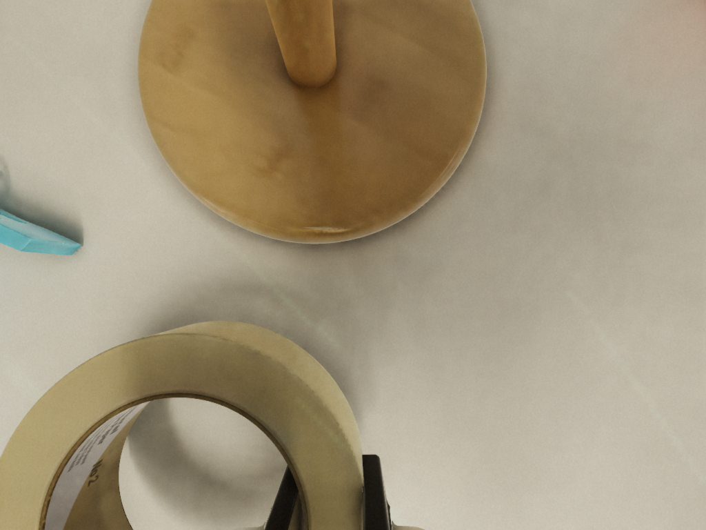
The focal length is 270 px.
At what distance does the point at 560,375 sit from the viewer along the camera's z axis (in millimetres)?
130

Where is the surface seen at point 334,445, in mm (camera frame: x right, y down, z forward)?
(-6, 55, 82)

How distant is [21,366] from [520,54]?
292mm

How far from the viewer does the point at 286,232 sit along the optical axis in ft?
0.397

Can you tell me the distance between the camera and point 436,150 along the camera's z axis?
12.1 centimetres

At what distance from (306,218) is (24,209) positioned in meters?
0.144

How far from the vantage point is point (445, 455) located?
0.423 feet

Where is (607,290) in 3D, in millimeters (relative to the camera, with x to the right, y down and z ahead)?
(125, 13, 132)

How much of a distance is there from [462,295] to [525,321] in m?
0.033

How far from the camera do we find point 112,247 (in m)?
0.133

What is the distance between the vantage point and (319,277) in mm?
132

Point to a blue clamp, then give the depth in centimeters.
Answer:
(29,235), 11.4 centimeters

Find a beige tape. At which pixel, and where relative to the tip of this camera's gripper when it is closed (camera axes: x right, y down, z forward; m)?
[78,490], offset (-0.086, -0.004, -0.008)

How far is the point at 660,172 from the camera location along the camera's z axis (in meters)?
0.134

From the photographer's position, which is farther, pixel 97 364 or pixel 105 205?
pixel 105 205

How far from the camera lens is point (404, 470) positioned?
129mm

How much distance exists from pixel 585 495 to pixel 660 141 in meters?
0.178
